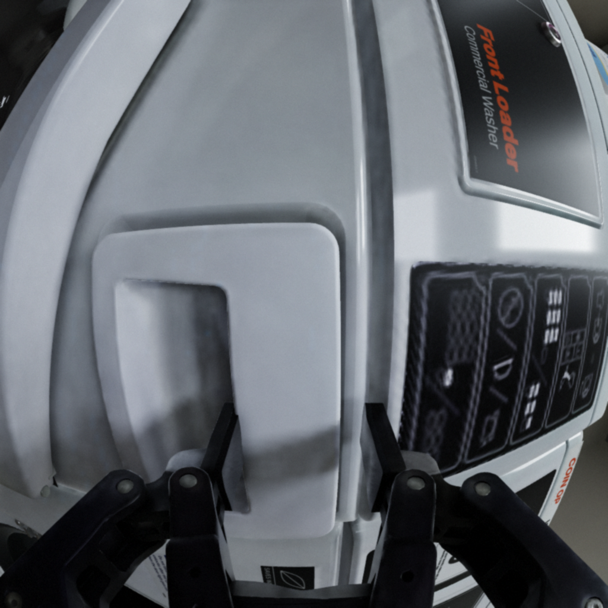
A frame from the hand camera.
Prompt: Between the spot at (242, 306) and the spot at (117, 487), what's closest to the camera?
Response: The spot at (117, 487), I think.

Prompt: does the spot at (195, 432) sit further than 0.06 meters away from the lens
Write 1 for yes and 0 for no.
Response: 1

Prompt: From this vantage point, how far off is the spot at (7, 323)?
Response: 0.080 meters from the camera.

Prompt: How far does the spot at (321, 306) lie from the point of view of this shot?
Response: About 0.101 meters.

Prompt: What distance separates the spot at (204, 399) from the camera?
Response: 0.130 meters, roughly.

Prompt: Distance of the spot at (124, 579) from the lens?
Response: It's about 0.054 meters away.

Prompt: Compute the norm of the vector from the spot at (7, 323) to the spot at (242, 306).
Response: About 0.095 meters.

